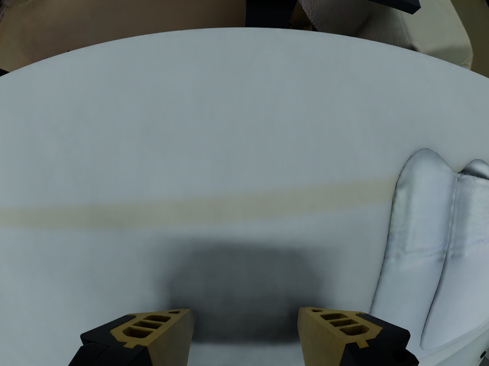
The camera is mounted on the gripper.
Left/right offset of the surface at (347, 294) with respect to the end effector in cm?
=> 6.0 right
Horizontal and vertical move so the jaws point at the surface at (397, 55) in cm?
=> 9.4 right and 15.5 up
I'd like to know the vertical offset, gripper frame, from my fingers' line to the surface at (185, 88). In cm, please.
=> 12.4 up
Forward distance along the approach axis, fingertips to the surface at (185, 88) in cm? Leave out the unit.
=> 0.9
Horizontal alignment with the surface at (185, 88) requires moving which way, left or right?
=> left
